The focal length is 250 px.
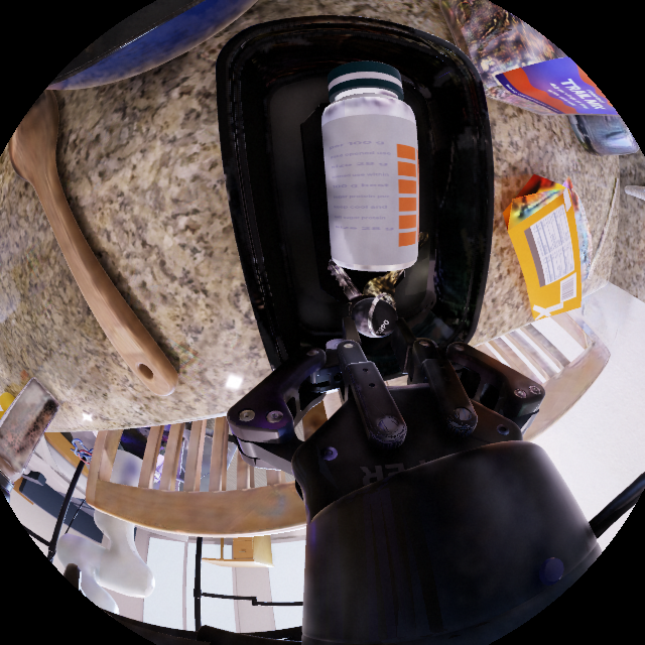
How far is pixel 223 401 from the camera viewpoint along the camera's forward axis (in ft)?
0.683

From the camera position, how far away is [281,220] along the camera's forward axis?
14.4 centimetres

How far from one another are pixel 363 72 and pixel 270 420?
15.1 centimetres

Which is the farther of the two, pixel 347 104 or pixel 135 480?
pixel 135 480

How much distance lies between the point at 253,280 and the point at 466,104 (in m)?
0.163

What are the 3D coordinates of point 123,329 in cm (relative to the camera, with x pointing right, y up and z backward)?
(-14.3, -0.5, -14.0)

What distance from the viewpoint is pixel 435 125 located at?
11.8cm

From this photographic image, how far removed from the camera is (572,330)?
333 mm

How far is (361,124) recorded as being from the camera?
0.274ft

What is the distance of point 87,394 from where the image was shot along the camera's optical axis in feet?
0.593

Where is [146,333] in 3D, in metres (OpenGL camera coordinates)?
(-0.133, -0.008, -0.157)

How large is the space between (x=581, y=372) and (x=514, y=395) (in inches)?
17.01

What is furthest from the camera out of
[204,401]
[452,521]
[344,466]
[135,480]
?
[135,480]

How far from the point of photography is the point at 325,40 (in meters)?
0.069

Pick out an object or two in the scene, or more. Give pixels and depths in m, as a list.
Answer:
- wooden utensil (106,302): 0.129 m
- wooden chair (225,511): 0.245 m
- white container (366,181): 0.097 m

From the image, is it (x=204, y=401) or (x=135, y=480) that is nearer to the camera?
(x=204, y=401)

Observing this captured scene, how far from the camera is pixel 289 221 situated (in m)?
0.145

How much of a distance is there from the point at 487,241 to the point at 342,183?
0.318ft
